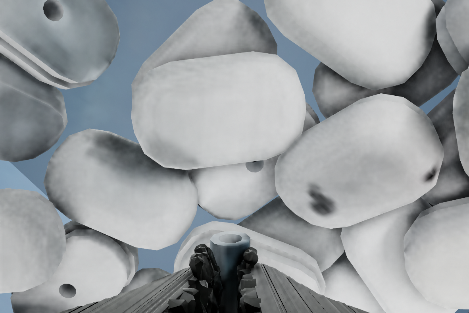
The horizontal offset in the image from the tool tip to the white rounded block at pixel (x=262, y=112) is 0.5 cm right.
From the wrist cam's viewpoint, getting the tool on the white rounded block at pixel (x=262, y=112) means going up.
